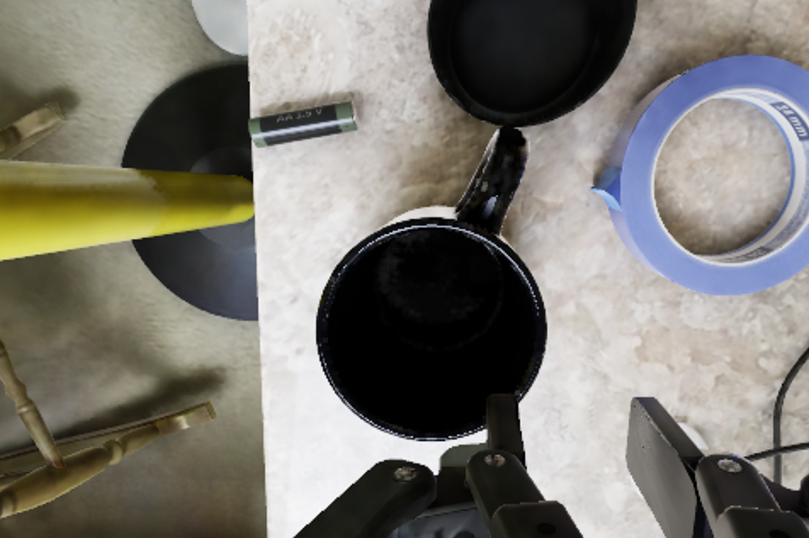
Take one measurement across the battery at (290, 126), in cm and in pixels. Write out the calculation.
Real span ≈ 5.0 cm
Edges: (250, 134), (356, 114)
Apparent span = √((356 - 250)² + (134 - 114)²) = 108 px
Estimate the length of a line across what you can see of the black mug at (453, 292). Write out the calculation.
Real span ≈ 7.7 cm
Edges: (393, 219), (530, 387)
Apparent span = √((530 - 393)² + (387 - 219)²) = 217 px
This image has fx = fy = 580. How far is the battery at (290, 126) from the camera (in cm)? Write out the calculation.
Depth = focal length · real span / apparent span = 580 · 5.0 / 108 = 26.9 cm
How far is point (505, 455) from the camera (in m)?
0.12
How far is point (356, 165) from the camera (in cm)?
28.9
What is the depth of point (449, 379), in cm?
26.6
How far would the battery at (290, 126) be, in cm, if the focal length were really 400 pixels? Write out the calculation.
Depth = focal length · real span / apparent span = 400 · 5.0 / 108 = 18.5 cm
